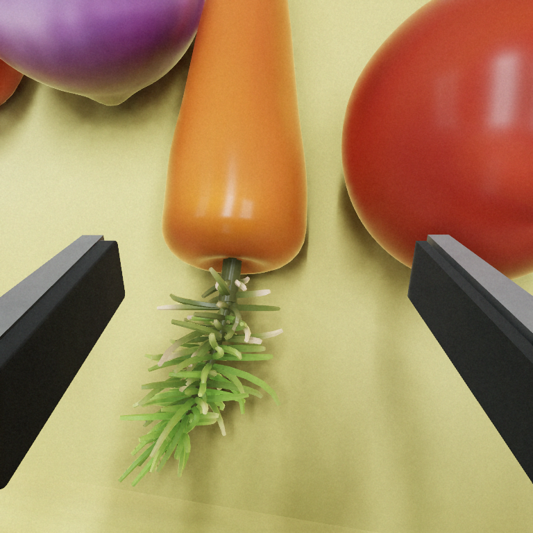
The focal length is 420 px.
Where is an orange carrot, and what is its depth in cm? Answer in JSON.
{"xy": [237, 196], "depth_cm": 11.5}
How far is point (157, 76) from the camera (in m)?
0.157
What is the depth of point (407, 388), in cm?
14.0
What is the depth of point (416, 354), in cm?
14.1
